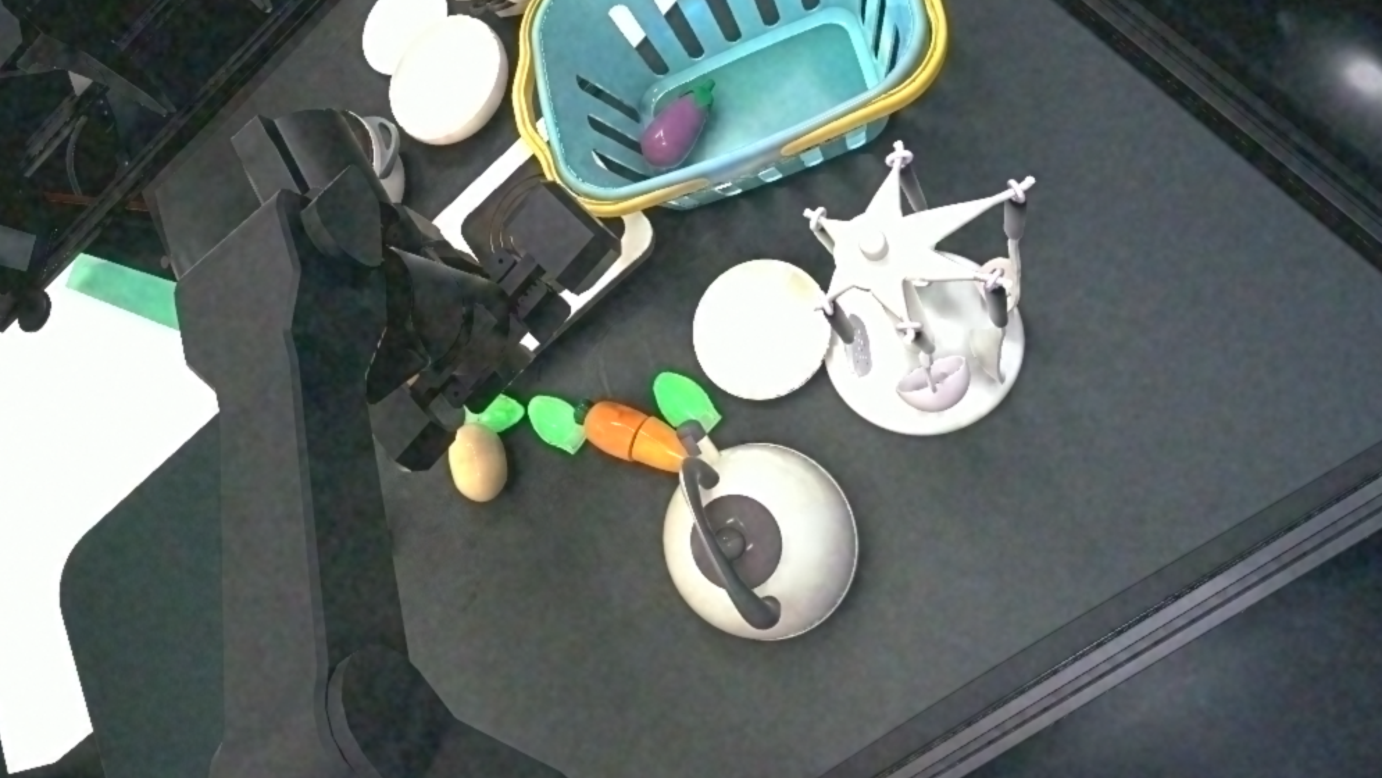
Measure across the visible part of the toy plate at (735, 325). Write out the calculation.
Physical size ≈ 9.8 cm
Edge pixels: (743, 262), (777, 394)
Apparent size = sqrt((777 - 743)^2 + (394 - 262)^2) = 136 px
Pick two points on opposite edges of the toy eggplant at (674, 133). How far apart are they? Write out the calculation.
Physical size ≈ 6.8 cm
Edge pixels: (647, 161), (712, 96)
Apparent size = sqrt((712 - 647)^2 + (161 - 96)^2) = 92 px
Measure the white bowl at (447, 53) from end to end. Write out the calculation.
Physical size ≈ 11.7 cm
Edge pixels: (402, 127), (495, 34)
Apparent size = sqrt((495 - 402)^2 + (127 - 34)^2) = 132 px
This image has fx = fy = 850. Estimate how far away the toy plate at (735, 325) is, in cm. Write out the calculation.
Distance from the camera = focal length * physical size / apparent size = 850 * 9.8 / 136 = 61.2 cm
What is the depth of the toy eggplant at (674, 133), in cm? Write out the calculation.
Distance from the camera = focal length * physical size / apparent size = 850 * 6.8 / 92 = 62.8 cm
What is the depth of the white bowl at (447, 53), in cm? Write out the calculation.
Distance from the camera = focal length * physical size / apparent size = 850 * 11.7 / 132 = 75.3 cm
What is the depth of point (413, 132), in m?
0.760
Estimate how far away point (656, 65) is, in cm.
69.0
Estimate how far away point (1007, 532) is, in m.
0.517
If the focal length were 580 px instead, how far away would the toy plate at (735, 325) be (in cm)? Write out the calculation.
Distance from the camera = focal length * physical size / apparent size = 580 * 9.8 / 136 = 41.8 cm
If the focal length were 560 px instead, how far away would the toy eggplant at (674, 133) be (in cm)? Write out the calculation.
Distance from the camera = focal length * physical size / apparent size = 560 * 6.8 / 92 = 41.4 cm
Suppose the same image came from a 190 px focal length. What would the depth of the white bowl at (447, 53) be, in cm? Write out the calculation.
Distance from the camera = focal length * physical size / apparent size = 190 * 11.7 / 132 = 16.8 cm
